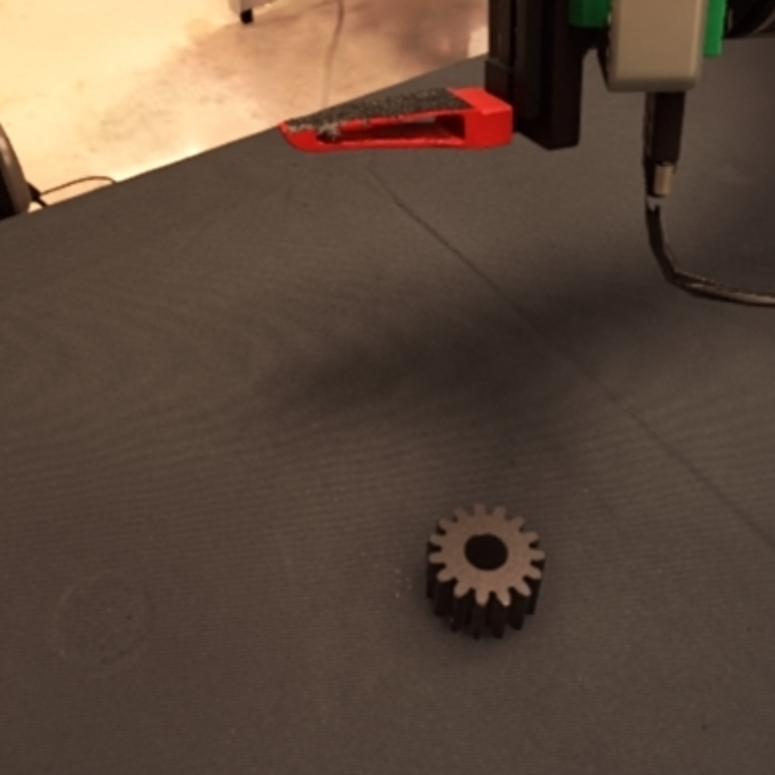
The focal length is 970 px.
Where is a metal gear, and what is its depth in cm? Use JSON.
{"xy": [465, 575], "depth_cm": 33.8}
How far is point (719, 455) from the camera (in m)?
0.40
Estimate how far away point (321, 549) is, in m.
0.38
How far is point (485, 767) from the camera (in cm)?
31.5
